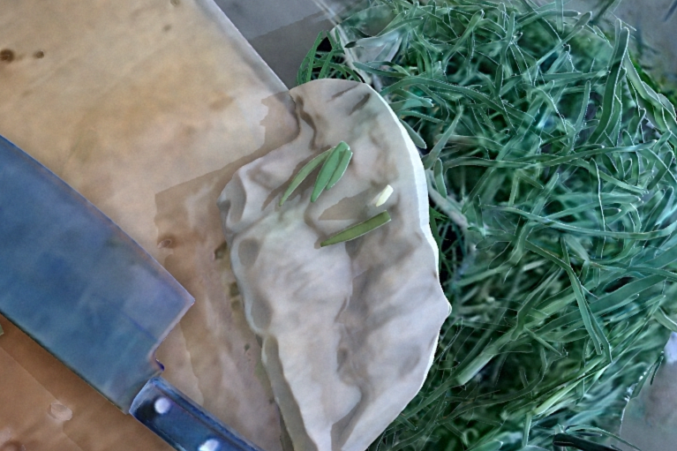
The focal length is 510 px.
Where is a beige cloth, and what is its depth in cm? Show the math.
Pixel: (297, 262)
Edges: (293, 88), (382, 431)
Apparent size = √((382 − 293)² + (431 − 88)²) = 354 px
Actual size ≈ 20.8 cm
Depth = focal length × actual size / apparent size = 510 × 20.8 / 354 = 30.0 cm
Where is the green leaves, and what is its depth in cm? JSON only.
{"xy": [566, 228], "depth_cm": 45.7}
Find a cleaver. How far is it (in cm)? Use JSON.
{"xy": [27, 243], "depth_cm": 26.5}
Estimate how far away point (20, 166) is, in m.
0.273
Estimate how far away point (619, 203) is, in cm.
50.5
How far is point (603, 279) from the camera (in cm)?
47.5
